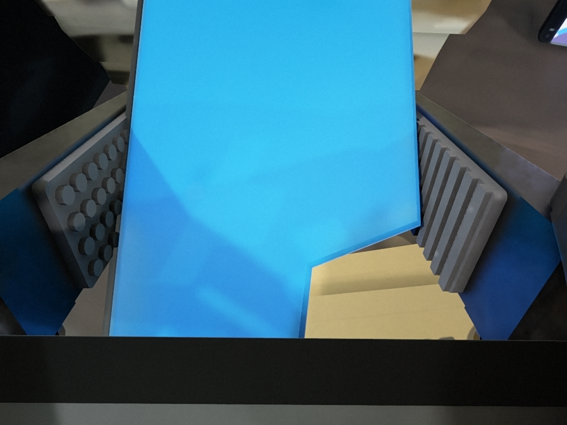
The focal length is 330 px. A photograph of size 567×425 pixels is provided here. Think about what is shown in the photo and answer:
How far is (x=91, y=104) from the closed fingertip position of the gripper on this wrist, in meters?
0.391

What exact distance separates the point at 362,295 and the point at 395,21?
155 millimetres

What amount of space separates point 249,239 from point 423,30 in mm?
194

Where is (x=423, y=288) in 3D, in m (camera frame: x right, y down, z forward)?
(0.085, 0.046, 0.199)

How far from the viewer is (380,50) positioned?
75 millimetres

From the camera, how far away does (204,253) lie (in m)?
0.066

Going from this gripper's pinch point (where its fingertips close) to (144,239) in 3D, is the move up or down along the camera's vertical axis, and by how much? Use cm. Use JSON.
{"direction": "down", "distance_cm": 3.3}

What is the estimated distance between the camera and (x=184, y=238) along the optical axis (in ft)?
0.219

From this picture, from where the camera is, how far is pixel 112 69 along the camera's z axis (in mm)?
297

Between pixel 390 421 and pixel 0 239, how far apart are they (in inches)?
1.93

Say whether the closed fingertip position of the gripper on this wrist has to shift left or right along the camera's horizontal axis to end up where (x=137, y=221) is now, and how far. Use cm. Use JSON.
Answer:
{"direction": "left", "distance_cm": 2.8}

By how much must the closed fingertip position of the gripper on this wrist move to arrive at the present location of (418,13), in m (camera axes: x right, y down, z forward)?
(0.077, -0.084, 0.081)

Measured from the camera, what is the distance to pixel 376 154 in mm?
70

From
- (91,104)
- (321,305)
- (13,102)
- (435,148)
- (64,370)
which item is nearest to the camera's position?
(64,370)

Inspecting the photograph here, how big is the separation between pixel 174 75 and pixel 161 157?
19 mm

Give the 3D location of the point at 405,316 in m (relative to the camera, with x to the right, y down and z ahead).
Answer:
(0.072, 0.062, 0.193)

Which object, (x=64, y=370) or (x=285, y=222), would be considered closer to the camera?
(x=64, y=370)

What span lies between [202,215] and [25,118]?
36.1 centimetres

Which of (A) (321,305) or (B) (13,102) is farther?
(B) (13,102)

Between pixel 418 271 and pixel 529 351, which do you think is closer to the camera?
pixel 529 351

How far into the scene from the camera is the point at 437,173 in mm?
65

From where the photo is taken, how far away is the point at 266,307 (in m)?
0.064

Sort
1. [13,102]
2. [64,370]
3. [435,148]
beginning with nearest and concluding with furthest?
[64,370] < [435,148] < [13,102]

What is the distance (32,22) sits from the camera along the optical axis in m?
0.317

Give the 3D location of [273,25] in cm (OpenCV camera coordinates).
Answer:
(-0.2, -4.3, 7.6)

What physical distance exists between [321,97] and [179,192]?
0.037 metres

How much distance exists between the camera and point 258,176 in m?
0.069
